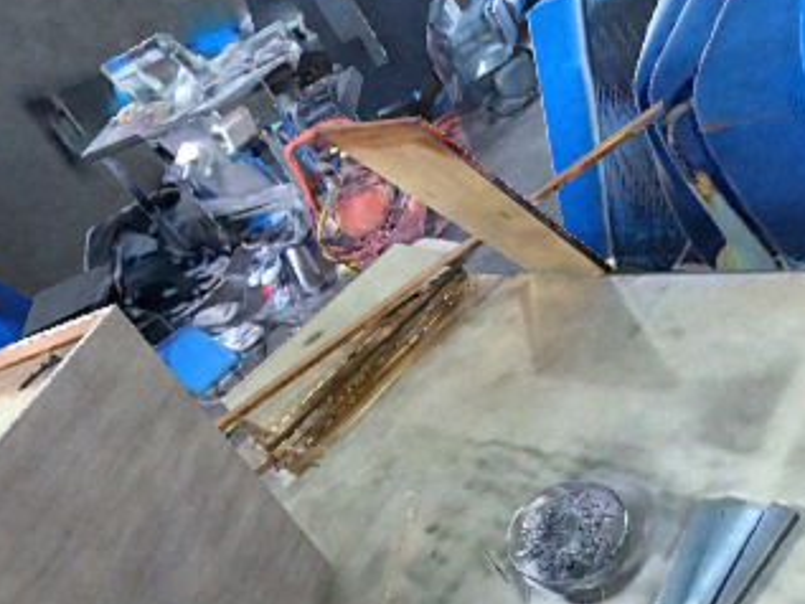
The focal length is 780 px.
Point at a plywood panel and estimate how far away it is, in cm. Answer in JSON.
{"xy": [387, 275], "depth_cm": 127.2}
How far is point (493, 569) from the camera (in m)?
0.783
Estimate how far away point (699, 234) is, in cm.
154.4
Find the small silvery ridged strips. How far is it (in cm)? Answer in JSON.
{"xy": [745, 531], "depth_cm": 66.3}
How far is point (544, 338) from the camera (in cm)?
105.3
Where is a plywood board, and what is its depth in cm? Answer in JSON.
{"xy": [422, 168], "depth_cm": 97.8}
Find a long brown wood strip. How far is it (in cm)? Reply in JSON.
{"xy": [308, 359], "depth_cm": 115.2}
